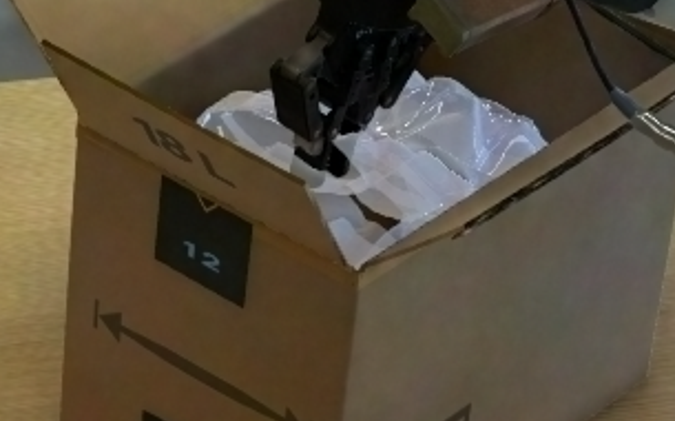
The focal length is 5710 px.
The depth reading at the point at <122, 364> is 3.46 meters.
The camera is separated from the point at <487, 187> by 3.35 meters.
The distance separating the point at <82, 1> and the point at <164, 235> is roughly 0.15 meters.
